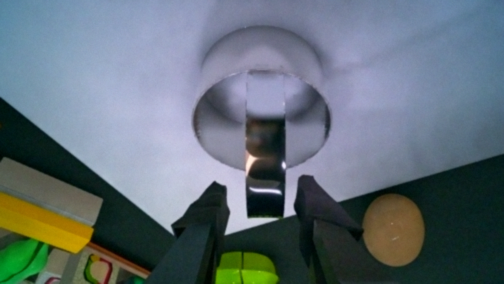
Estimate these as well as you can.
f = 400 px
<question>Which direction and how far sideways to align the fingertips with the yellow grey block at (38, 182), in cm?</question>
<answer>left 14.8</answer>
<question>Figure out the distance from the fingertips to the spot at pixel (482, 235). Report lengths in cm.</question>
<answer>25.1</answer>
<question>What distance lies between the spot at pixel (463, 203) and the tips of the gripper, in cm?</question>
<answer>20.3</answer>
<question>how far is the yellow grey block at (38, 182) in front of gripper along the direction its pointing
Report lengths in cm.</question>
<answer>8.5</answer>
<question>How far forward until the jaws are level with the spot at pixel (481, 76), in cm?</question>
<answer>6.3</answer>
